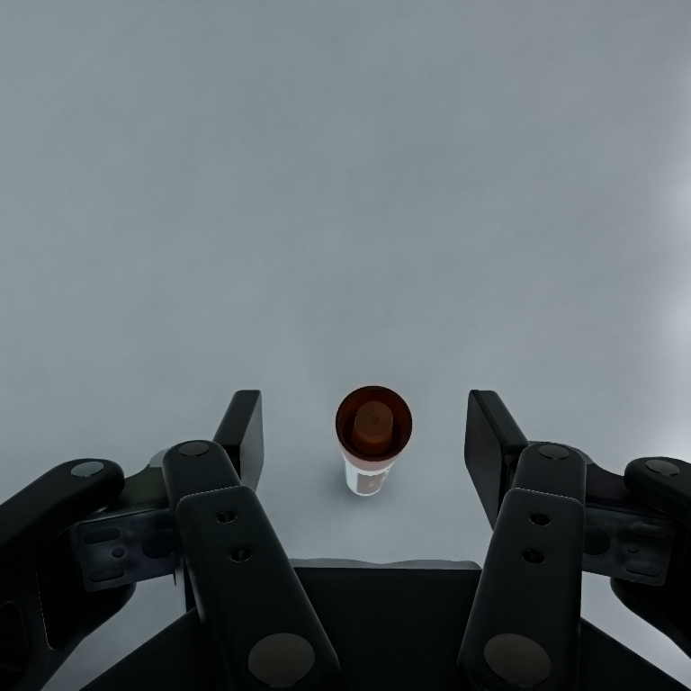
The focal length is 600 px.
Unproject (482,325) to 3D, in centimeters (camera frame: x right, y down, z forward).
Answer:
(6.7, -1.0, 29.1)

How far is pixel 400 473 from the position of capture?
0.880 feet

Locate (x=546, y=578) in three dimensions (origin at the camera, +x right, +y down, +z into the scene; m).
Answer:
(0.024, 0.028, 0.073)

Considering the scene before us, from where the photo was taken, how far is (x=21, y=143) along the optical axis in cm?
32.8

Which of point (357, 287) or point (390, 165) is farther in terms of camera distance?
point (390, 165)

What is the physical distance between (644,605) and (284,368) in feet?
0.653

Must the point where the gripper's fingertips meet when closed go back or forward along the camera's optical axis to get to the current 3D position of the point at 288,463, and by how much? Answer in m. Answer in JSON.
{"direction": "forward", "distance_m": 0.107}

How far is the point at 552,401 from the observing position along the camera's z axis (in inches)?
10.95

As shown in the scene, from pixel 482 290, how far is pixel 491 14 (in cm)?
17.8

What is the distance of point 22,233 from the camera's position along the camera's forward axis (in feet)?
1.017

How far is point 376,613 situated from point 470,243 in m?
0.251

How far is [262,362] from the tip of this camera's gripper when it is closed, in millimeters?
131

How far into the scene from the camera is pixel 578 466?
4.26 inches

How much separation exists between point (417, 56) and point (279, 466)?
244 mm

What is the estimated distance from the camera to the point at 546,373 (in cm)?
28.3

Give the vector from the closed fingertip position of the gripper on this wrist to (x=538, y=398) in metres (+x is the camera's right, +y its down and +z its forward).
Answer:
(0.085, 0.005, 0.116)

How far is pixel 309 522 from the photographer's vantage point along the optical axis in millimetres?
262

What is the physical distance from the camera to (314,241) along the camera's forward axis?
307mm

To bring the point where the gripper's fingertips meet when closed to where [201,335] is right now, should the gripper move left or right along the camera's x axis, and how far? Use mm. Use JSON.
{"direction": "left", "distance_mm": 75}

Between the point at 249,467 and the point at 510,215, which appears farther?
the point at 510,215

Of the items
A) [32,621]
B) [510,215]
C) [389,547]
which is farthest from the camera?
[510,215]

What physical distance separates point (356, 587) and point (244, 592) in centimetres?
1.8

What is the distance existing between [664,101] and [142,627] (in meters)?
0.373

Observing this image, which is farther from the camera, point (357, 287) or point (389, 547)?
point (357, 287)

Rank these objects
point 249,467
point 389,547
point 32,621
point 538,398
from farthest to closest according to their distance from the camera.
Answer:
point 538,398, point 389,547, point 249,467, point 32,621

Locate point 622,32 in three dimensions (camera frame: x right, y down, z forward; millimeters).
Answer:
(161, -182, 348)

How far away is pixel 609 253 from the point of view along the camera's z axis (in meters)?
0.303
